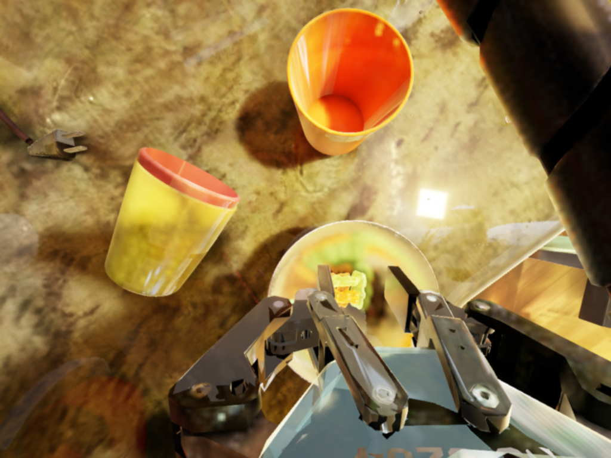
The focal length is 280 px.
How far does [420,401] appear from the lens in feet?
0.242

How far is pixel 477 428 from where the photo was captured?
66 millimetres

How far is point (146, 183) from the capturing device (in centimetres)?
17.2

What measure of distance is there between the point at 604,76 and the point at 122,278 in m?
0.229

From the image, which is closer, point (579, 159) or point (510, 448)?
point (579, 159)

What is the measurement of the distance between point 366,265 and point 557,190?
0.713ft

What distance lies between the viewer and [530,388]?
10.0 centimetres

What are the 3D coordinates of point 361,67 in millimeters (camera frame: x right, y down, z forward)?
(41, -120, 205)

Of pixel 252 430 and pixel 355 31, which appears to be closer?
pixel 252 430

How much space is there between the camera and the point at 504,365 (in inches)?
4.48

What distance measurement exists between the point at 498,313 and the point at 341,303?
0.139 meters

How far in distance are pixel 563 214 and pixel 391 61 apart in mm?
187

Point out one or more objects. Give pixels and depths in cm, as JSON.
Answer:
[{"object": "power cable", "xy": [61, 147], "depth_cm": 23.0}, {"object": "orange gummy sweet", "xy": [351, 294], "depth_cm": 23.1}, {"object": "plastic container", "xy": [367, 73], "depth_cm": 20.6}, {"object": "red cup", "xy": [189, 175], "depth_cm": 23.6}]

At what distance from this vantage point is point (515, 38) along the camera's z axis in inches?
1.03

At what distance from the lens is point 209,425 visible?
70 millimetres

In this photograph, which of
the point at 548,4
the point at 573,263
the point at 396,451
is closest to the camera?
the point at 548,4

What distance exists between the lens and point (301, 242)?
0.206 m

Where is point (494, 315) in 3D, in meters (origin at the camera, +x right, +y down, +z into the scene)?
(0.076, 0.035, 0.111)
